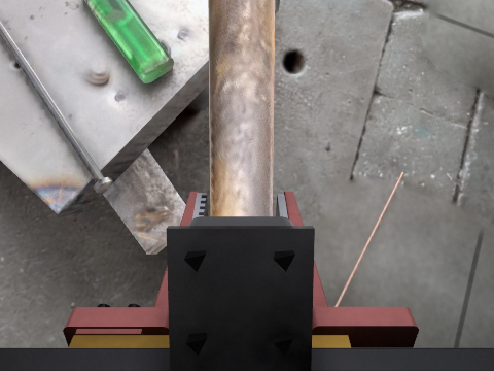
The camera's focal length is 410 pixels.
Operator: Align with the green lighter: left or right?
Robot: left
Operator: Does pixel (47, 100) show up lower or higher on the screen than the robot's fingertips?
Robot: higher
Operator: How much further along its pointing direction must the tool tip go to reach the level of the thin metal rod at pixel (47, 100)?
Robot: 9.2 cm
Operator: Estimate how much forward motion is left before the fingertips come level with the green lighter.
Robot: 12.4 cm
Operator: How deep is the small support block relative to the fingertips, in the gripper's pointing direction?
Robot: 7.7 cm
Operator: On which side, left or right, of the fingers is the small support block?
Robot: left
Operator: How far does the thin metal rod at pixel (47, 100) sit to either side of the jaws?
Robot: left 11.6 cm
